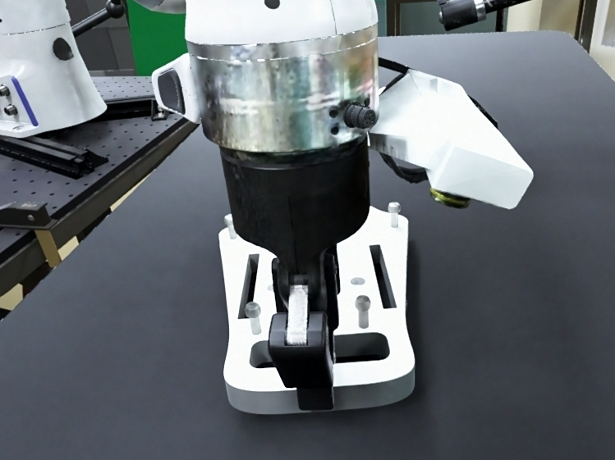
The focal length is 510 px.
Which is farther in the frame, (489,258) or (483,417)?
(489,258)

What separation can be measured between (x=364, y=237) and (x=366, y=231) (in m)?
0.011

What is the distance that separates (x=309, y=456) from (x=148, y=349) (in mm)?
168

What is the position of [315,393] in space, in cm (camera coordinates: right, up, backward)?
(0.5, -10.0, -32.1)

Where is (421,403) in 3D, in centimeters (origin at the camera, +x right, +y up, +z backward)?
(8.0, -12.0, -36.2)

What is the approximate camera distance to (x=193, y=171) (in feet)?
2.320

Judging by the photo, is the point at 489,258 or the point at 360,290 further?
the point at 489,258

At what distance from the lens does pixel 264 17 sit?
19.0cm

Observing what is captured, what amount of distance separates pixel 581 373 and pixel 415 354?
11.7 cm

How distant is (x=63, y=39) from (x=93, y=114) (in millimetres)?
116

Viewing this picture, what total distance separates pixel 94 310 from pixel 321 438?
0.827ft

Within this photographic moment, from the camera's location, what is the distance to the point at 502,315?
424 mm

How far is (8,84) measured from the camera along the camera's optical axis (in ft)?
2.430

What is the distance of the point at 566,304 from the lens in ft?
1.400

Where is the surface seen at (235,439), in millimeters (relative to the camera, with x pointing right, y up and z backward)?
(-48, -140, -354)

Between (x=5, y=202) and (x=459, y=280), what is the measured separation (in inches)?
22.34

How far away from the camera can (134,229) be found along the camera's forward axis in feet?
1.947

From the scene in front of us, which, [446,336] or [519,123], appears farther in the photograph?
[519,123]

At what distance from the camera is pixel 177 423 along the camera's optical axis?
36.9cm

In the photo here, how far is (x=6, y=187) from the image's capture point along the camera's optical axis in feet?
2.305

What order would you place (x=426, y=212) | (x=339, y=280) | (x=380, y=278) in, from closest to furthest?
(x=339, y=280)
(x=380, y=278)
(x=426, y=212)

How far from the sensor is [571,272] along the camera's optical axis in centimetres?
45.9

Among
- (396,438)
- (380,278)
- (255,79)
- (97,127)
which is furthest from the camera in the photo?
(97,127)
